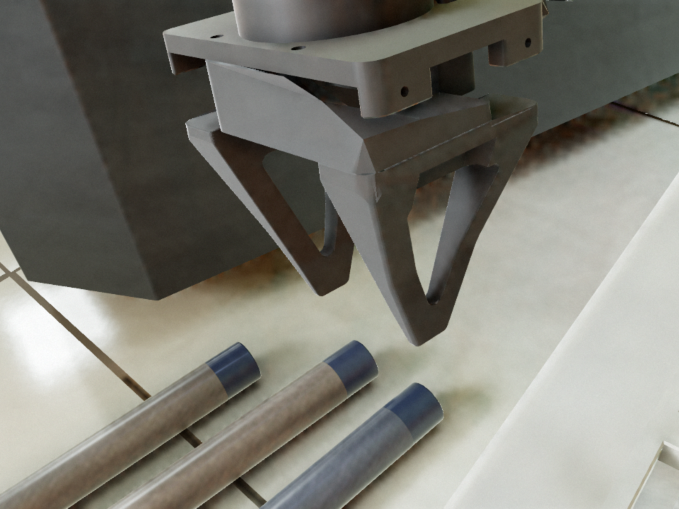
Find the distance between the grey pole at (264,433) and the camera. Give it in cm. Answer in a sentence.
It's about 37.7 cm away.
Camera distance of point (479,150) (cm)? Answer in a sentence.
I'd estimate 21.4 cm.
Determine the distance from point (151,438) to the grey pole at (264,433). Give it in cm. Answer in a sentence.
They're about 6.0 cm apart.
